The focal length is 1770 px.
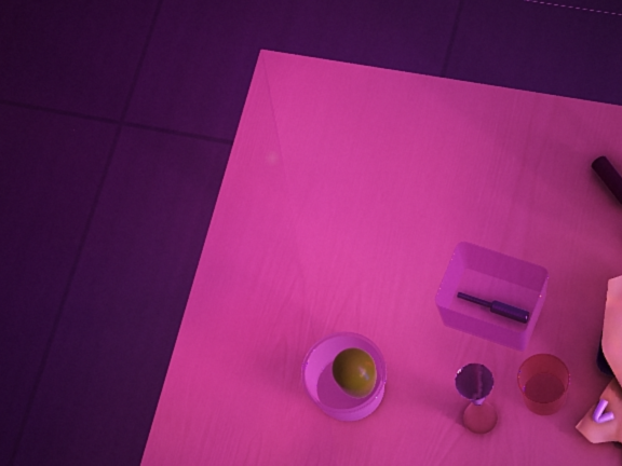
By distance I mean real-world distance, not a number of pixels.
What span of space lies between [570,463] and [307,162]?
577 mm

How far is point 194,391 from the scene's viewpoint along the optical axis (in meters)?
2.444

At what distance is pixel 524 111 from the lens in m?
2.539

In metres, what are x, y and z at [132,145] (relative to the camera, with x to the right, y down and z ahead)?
(-0.350, -0.172, 3.469)

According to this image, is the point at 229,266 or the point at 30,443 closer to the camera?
the point at 229,266

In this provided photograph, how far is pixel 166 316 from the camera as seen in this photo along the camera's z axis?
331.8cm

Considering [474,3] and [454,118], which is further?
[474,3]

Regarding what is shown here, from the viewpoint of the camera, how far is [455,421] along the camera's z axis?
7.797 ft

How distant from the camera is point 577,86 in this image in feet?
11.107

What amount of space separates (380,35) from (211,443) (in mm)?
1300

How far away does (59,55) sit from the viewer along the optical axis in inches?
140.56

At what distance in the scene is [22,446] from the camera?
3.258 metres

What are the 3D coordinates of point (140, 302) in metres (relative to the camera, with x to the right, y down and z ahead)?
(-0.321, 0.131, 3.336)

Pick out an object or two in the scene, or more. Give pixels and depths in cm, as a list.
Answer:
- fruit (351,373): 230.8 cm
- small dark cylinder (606,176): 245.8 cm
- metal jigger (479,422): 233.9 cm
- tumbler (548,387): 236.4 cm
- clear box (510,285): 243.7 cm
- dark utensil (495,306): 240.9 cm

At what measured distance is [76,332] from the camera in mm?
3331

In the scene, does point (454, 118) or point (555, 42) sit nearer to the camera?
point (454, 118)

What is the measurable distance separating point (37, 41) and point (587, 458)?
1.702 m

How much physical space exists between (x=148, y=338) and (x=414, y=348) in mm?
989
